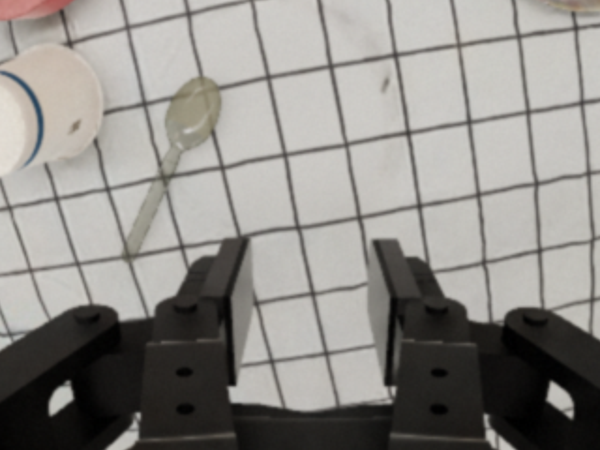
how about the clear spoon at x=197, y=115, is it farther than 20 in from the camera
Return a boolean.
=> false
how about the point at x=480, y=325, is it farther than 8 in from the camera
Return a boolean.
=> false
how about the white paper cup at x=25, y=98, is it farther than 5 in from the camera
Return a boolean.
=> true
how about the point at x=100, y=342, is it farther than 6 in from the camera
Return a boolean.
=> false
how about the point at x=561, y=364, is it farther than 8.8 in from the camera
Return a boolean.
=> false
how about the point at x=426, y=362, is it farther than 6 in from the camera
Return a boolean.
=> false
